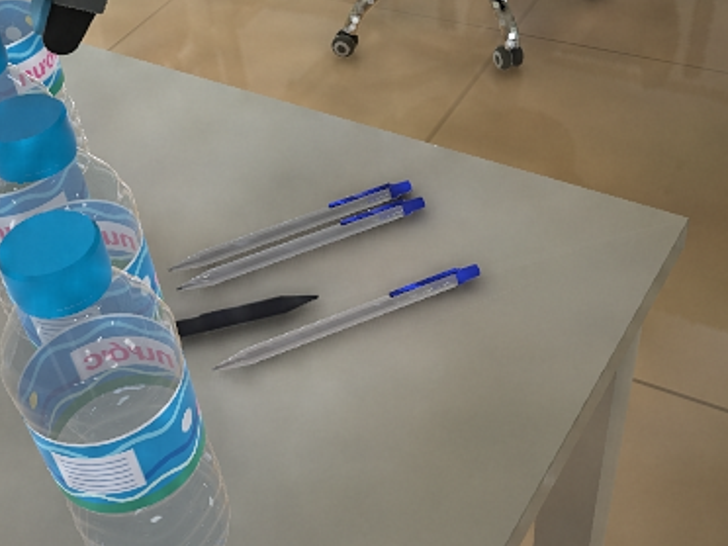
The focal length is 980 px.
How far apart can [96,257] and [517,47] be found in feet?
5.748

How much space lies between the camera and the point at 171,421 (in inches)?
12.61

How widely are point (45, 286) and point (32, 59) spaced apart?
271mm

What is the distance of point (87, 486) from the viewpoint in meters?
0.323

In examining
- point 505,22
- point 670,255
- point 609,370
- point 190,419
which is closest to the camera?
point 190,419

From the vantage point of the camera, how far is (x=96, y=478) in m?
0.319

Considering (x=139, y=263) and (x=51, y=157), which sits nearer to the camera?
(x=51, y=157)

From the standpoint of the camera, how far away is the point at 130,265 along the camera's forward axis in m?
0.365

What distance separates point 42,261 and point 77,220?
1.9 centimetres

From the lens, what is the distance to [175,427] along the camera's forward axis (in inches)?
12.74

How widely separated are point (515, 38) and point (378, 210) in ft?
4.863

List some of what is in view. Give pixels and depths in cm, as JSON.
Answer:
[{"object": "pen", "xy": [276, 251], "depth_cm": 50.5}, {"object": "water bottle", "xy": [134, 408], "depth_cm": 30.2}]

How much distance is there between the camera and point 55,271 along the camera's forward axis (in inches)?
10.78

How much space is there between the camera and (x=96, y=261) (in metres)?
0.282

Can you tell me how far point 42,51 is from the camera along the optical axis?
0.510 meters

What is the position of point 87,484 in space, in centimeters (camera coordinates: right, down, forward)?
(-9.2, 7.0, 32.2)

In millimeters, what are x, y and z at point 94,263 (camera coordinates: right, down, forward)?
(-78, -3, 282)

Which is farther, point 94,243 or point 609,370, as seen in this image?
point 609,370
